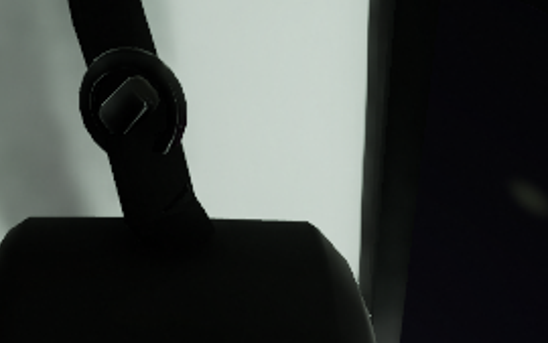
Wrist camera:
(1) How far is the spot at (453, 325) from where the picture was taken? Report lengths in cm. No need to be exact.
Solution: Depth: 19 centimetres.
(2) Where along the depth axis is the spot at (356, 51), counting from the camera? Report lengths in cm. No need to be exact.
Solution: Close to 16 centimetres.
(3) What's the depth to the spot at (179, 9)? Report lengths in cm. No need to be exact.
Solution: Around 15 centimetres.
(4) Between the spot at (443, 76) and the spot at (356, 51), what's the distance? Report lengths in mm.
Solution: 21 millimetres or so.
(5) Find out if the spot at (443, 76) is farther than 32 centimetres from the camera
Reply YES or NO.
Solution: NO
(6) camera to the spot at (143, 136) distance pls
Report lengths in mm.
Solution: The depth is 84 millimetres.
